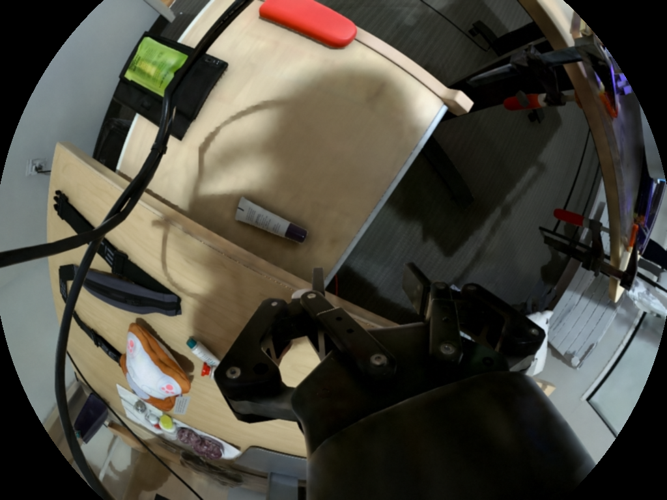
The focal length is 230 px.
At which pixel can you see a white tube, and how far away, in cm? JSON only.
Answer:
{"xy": [253, 215], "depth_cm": 24.0}

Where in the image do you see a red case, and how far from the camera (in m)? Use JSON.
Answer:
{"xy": [312, 13], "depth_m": 0.159}

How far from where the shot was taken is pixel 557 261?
1152mm

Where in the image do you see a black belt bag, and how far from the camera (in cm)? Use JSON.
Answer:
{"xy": [139, 301], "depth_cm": 18.4}

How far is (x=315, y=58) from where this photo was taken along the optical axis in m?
0.197

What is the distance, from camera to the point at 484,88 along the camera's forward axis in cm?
31.0

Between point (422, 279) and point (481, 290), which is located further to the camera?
point (422, 279)

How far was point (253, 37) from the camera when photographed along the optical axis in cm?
18.0

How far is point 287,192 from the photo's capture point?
0.808ft

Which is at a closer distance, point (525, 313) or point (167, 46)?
point (167, 46)

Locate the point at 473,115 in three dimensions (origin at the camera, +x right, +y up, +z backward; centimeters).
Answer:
(66.0, 63.2, -83.5)

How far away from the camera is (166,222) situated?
178 mm

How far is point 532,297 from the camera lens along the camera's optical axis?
1202 millimetres

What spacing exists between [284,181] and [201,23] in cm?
25.4

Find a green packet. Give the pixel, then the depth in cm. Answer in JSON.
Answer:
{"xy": [146, 71], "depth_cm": 15.8}

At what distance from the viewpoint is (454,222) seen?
3.287ft

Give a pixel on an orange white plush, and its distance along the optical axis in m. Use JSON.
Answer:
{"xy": [140, 367], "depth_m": 0.174}

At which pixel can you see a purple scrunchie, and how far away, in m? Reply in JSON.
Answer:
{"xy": [202, 446], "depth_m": 0.286}

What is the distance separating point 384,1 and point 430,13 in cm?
23.6

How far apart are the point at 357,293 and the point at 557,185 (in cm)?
146.6

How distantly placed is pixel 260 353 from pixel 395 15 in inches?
50.70

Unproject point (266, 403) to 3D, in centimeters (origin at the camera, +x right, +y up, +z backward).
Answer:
(-2.3, -5.2, -6.5)

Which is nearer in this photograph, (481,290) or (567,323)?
(481,290)
